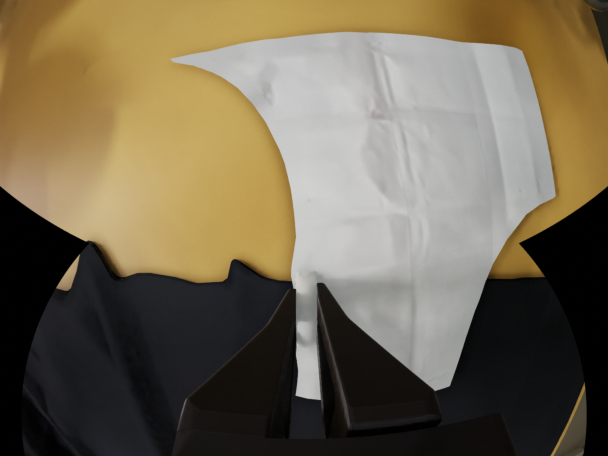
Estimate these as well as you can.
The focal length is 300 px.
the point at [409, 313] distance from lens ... 5.0 inches
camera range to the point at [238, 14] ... 5.4 inches
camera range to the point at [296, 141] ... 5.3 inches
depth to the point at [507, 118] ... 5.4 inches
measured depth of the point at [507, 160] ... 5.4 inches
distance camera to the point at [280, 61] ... 5.4 inches
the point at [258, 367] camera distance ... 2.7 inches
